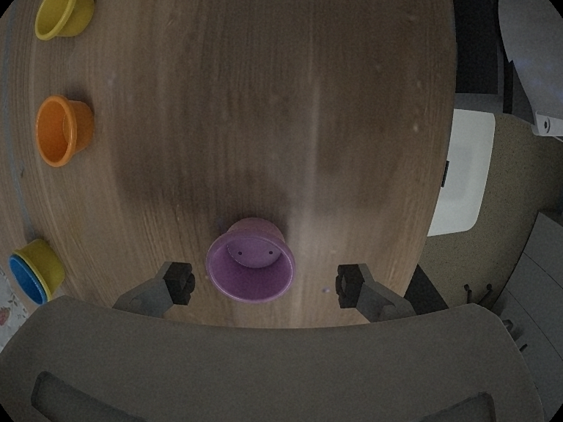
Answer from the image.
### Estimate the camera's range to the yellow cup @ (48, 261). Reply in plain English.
Around 18 centimeters.

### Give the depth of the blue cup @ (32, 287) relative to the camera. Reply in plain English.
Depth: 18 centimeters.

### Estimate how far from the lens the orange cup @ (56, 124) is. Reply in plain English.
13 centimeters or so.

